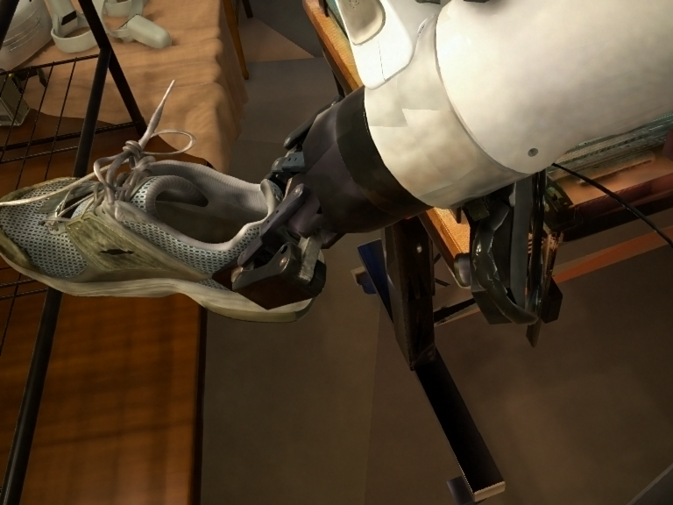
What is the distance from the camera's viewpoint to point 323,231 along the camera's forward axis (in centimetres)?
36.7

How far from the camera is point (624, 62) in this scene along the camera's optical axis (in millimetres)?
232

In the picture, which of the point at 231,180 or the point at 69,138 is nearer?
the point at 231,180

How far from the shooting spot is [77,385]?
69.8 cm

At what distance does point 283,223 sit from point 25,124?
80.8 centimetres

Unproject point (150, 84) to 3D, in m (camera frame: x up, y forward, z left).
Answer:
(0.270, 1.053, 0.299)

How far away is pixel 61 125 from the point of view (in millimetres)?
1017

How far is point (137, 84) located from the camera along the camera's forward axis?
3.470 feet

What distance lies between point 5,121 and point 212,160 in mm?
367

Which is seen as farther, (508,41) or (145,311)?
(145,311)

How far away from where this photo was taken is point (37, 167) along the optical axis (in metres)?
0.957

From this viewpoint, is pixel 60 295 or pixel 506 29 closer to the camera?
pixel 506 29

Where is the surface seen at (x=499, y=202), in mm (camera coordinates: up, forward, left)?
(26, 336, -83)

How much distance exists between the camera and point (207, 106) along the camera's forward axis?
995 mm

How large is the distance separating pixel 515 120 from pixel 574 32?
0.043 meters

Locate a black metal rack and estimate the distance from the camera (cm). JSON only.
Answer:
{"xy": [119, 79], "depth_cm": 89.5}

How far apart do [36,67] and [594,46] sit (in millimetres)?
810

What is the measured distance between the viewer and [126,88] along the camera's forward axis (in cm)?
91.0
